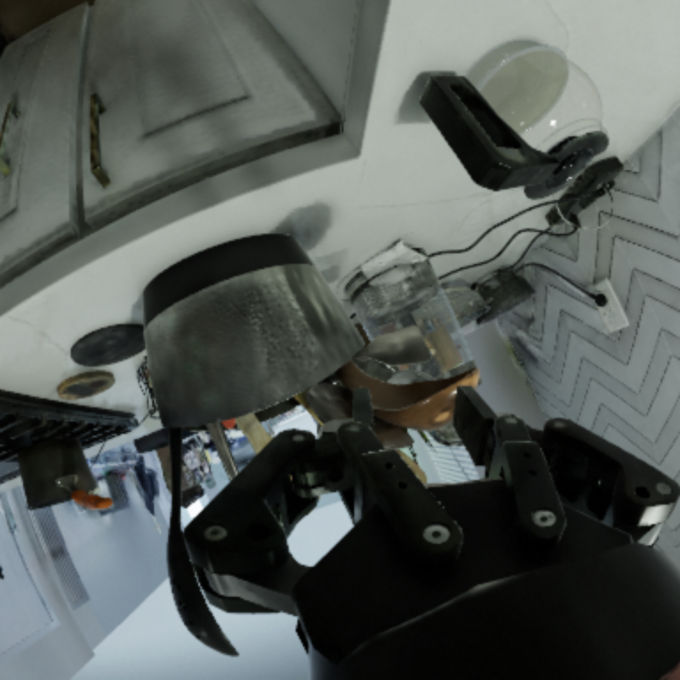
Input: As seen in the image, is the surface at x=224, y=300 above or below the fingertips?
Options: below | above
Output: above
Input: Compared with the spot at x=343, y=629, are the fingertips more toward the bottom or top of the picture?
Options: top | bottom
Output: top
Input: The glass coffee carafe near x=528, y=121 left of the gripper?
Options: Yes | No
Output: No
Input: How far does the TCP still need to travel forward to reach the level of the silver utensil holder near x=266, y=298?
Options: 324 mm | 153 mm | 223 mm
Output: 153 mm
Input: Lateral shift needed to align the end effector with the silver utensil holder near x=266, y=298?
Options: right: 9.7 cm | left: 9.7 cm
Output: left: 9.7 cm
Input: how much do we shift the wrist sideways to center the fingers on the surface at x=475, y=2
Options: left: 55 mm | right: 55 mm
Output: right: 55 mm
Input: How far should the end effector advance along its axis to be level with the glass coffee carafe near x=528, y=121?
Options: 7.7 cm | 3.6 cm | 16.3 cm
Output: 7.7 cm
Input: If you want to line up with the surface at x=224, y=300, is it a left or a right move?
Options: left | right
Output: left
